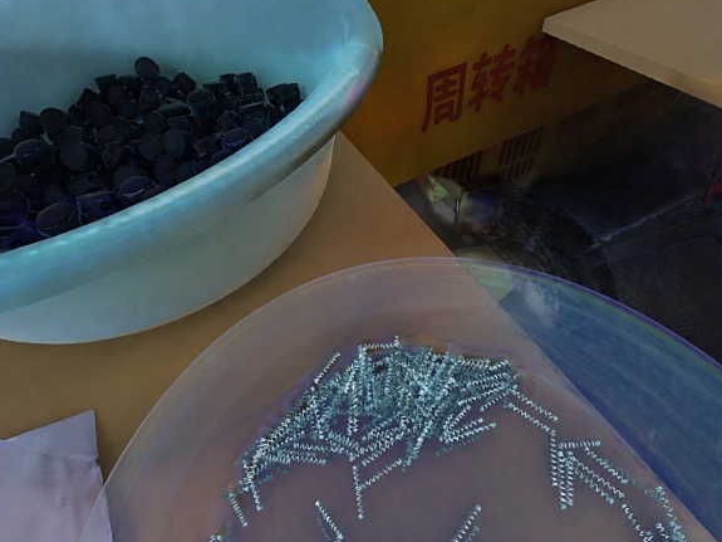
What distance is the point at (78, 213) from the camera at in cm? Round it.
16

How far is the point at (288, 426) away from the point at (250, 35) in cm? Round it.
28

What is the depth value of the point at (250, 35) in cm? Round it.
29

